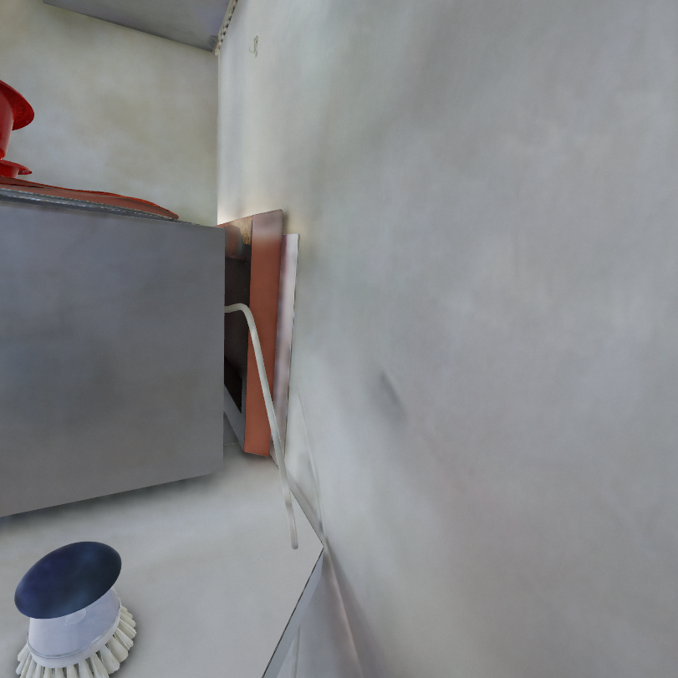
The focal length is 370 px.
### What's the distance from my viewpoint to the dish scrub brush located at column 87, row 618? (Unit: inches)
8.3 inches

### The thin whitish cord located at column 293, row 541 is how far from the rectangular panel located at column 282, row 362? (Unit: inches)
8.3 inches

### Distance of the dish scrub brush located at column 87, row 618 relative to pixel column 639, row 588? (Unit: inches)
11.6 inches

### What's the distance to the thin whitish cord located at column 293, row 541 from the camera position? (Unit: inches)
14.0 inches

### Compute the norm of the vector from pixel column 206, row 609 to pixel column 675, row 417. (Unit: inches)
13.1 inches

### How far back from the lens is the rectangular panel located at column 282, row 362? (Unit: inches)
18.6 inches

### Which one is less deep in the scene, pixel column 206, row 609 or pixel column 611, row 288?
pixel column 611, row 288

